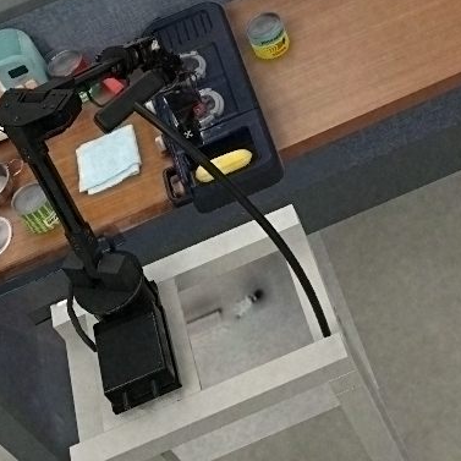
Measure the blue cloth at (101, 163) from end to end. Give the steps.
True size ≈ 10.4 cm
Opposite edges: (79, 173), (138, 148)
Size in pixels = sqrt((138 - 79)^2 + (173 - 148)^2) = 64 px
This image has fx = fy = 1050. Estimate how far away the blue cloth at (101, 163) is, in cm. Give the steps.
Distance from the camera = focal length * true size / size in pixels = 1050 * 10.4 / 64 = 170.6 cm
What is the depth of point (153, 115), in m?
1.23
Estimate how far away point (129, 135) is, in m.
1.76
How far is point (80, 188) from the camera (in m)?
1.71
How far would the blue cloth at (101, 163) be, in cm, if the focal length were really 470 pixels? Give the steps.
Distance from the camera = focal length * true size / size in pixels = 470 * 10.4 / 64 = 76.4 cm
